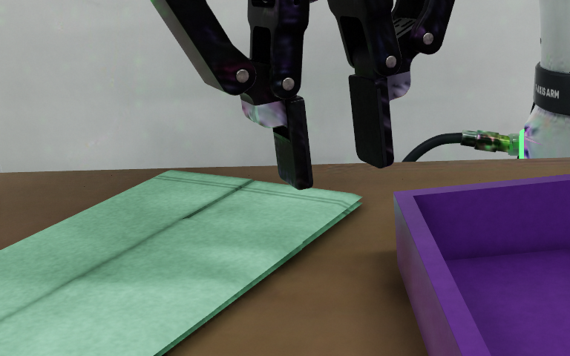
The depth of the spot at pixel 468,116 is 1112 mm.
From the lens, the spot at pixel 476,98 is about 1099 mm away.
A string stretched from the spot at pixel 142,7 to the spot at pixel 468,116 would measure 575 mm.
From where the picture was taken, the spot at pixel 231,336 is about 298 mm away.
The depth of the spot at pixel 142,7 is 1186 mm.
